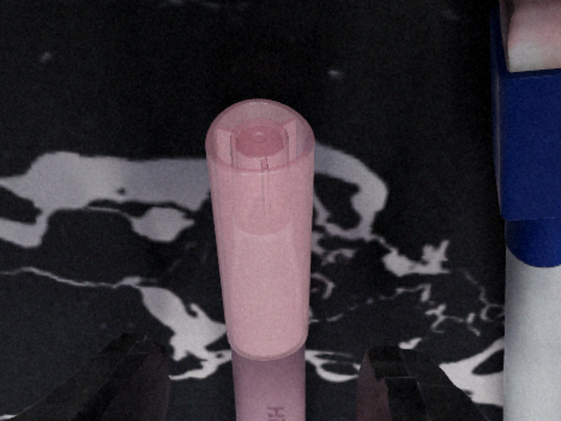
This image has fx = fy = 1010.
I want the one farther from the camera, pixel <12, 337> or the pink cap at <259, 281>. Pixel <12, 337> is the farther one.
I want the one farther from the camera, pixel <122, 149> or pixel <74, 329>. Pixel <74, 329> is the farther one.
What depth would a depth sensor at the camera report for the white marker at <528, 300> in cm? Roughly 13.3 centimetres from the viewpoint.
Distance of pixel <115, 216> from the lens in cm? Around 14.0 centimetres.
What's the camera's distance to pixel <118, 85> in cm? It's roughly 12.2 centimetres from the lens.
Report the point-to-point distance between the white marker at <528, 300> and pixel <74, 329>. Answer in cm. 7.1 centimetres or so.
Between pixel <376, 251> and the pink cap at <259, 281>, how far is it in cm? About 2.2 centimetres, straight-line.
Check whether the distance from the camera to pixel <376, 251> is below 7.1 centimetres. True or false? False.
